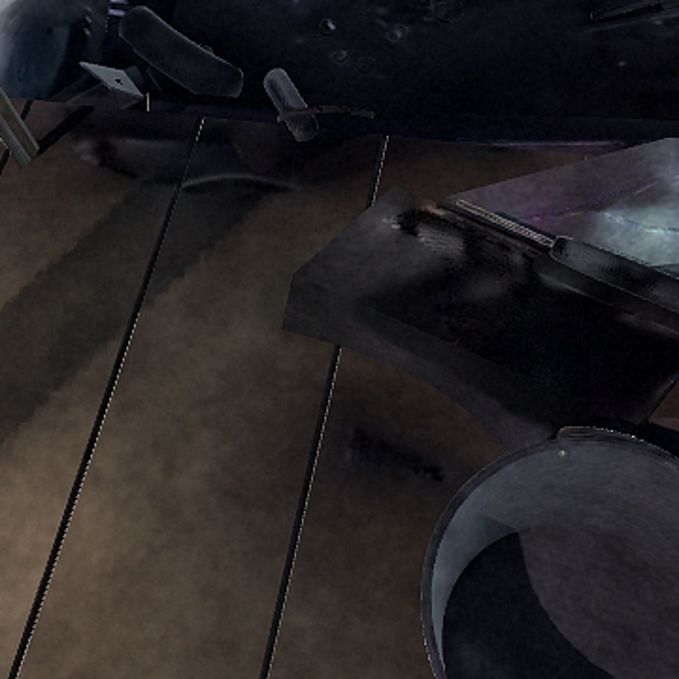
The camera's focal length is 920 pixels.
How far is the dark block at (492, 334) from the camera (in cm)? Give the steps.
Physical span ≈ 26.2 cm
Endpoints: (318, 252), (649, 409)
Span in the image = sqrt((649 - 318)^2 + (409 - 252)^2) = 366 px
Distance from the camera = focal length * physical span / span in the image = 920 * 26.2 / 366 = 65.9 cm
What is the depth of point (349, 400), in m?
0.733
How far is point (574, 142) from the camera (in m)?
0.946
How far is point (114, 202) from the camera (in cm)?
84.8
